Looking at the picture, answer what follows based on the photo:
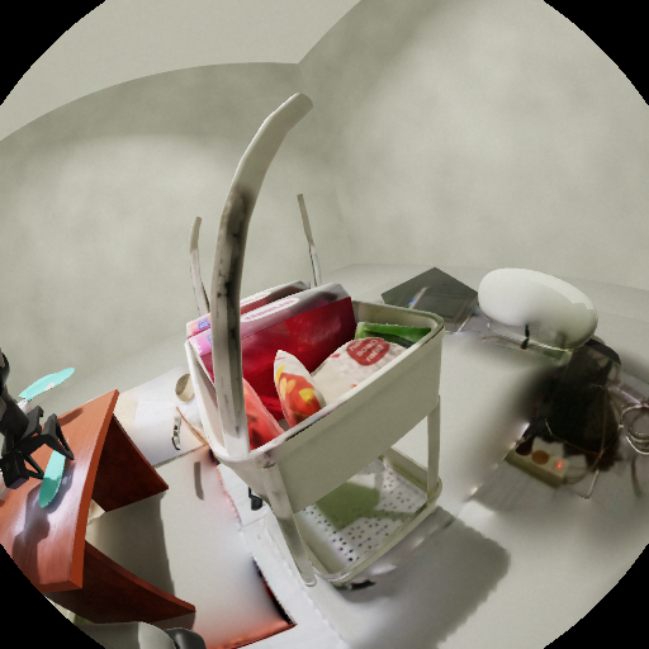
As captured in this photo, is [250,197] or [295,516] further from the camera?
[295,516]

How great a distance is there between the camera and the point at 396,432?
25.3 centimetres

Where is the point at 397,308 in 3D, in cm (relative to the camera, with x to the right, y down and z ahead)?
(8.9, -1.9, 32.1)

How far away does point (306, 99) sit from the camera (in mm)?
128

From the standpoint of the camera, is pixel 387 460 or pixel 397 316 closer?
pixel 397 316

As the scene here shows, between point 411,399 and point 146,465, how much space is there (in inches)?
28.00

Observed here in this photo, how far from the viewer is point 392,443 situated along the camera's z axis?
0.838 feet

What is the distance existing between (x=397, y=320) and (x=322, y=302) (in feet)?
0.333

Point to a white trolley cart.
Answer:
(351, 462)

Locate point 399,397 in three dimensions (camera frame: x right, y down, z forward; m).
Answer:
(0.070, 0.067, 0.237)

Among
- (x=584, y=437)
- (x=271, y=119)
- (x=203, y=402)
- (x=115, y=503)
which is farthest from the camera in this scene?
(x=115, y=503)

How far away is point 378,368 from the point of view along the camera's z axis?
0.275 meters

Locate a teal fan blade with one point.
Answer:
(56, 379)

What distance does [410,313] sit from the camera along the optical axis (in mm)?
303

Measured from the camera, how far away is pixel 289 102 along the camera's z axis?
126 mm

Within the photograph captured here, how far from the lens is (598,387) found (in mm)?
442

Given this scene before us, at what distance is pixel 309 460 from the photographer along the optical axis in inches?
7.50

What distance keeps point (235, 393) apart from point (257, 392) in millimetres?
176

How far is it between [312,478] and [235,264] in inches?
6.96
